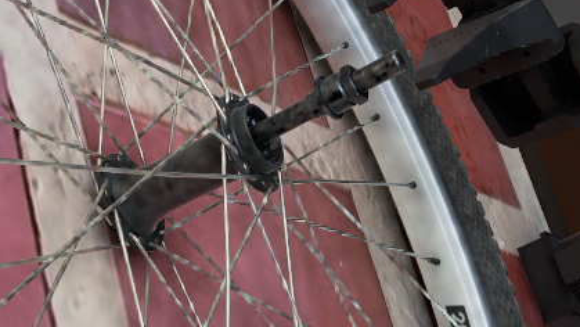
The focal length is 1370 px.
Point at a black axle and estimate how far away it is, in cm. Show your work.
Location: (350, 86)
Opposite edges: (318, 76), (337, 120)
Size in the image = √((337 − 318)² + (120 − 76)²) = 48 px
Physical size ≈ 1.9 cm
Depth = focal length × physical size / size in the image = 1370 × 1.9 / 48 = 54.2 cm
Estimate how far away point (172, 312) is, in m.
0.579
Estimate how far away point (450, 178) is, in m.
0.820
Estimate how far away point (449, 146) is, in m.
0.832
